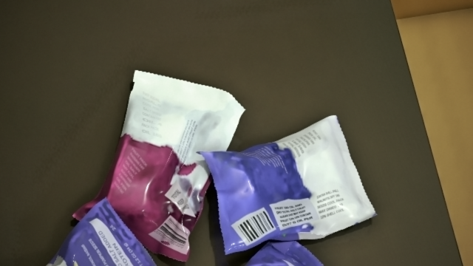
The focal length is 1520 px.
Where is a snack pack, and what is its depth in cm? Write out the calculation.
Position in the image: (272, 189)
Edges: (275, 141), (301, 239)
Size in the image = √((301 − 275)² + (239 − 141)²) = 101 px
True size ≈ 6.5 cm
Depth = focal length × true size / size in the image = 1520 × 6.5 / 101 = 97.8 cm
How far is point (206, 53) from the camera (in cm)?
98.7
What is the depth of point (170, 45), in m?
0.988
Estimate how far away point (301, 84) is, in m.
0.981
